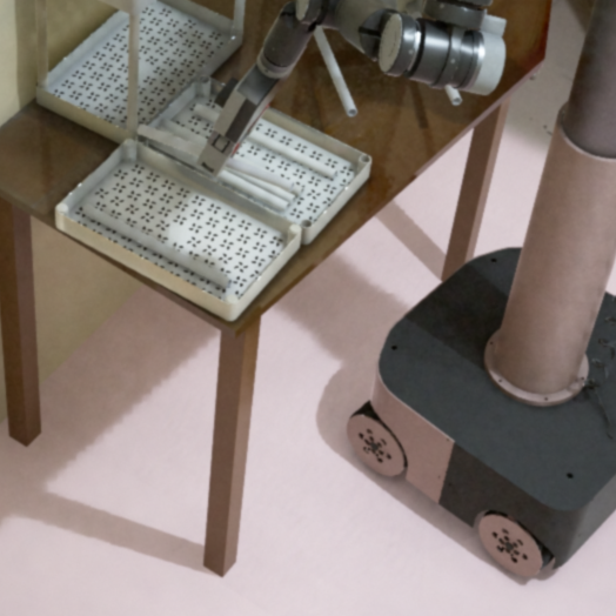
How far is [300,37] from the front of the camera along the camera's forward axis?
2.31 m

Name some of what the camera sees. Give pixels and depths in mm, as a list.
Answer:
- light grey rod (270, 176): 2595 mm
- white tray (322, 215): 2636 mm
- white rod (309, 160): 2732 mm

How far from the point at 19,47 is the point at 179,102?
0.27m

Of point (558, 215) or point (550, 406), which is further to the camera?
point (550, 406)

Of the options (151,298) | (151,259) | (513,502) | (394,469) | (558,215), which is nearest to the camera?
(151,259)

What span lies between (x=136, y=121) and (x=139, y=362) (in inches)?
32.09

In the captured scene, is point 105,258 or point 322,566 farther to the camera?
point 322,566

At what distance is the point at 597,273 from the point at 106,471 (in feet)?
3.26

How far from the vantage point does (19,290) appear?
9.617ft

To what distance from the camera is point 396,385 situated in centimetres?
312.5

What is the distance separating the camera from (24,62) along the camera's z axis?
2743mm

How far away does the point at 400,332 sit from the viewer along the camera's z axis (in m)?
3.21

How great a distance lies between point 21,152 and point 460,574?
1116 mm

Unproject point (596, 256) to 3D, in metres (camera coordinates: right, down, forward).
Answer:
(0.473, -0.084, 2.855)

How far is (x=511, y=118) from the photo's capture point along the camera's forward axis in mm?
3975

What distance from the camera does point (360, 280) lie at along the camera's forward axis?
142.09 inches

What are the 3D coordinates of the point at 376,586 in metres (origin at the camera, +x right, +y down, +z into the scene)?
(0.124, 0.500, 3.128)

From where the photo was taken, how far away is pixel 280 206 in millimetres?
2666
